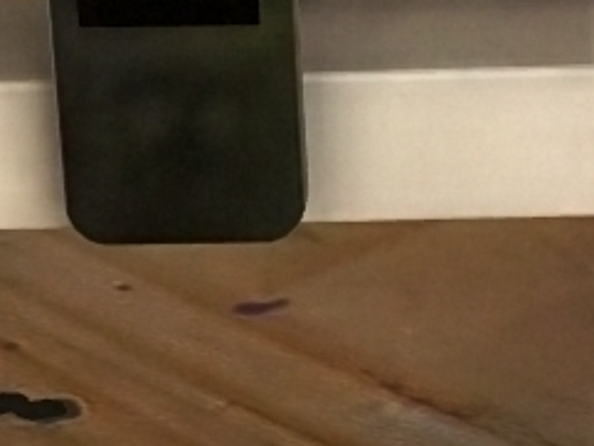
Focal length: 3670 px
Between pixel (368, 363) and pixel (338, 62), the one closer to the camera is pixel (338, 62).
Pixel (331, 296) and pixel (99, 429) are 4.8 centimeters apart.
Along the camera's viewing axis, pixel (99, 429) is 48.9 centimeters out.
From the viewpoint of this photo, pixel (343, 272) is 52.9 centimeters away.
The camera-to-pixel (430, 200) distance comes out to 33.5 centimeters.
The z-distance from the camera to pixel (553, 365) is 49.5 centimeters.
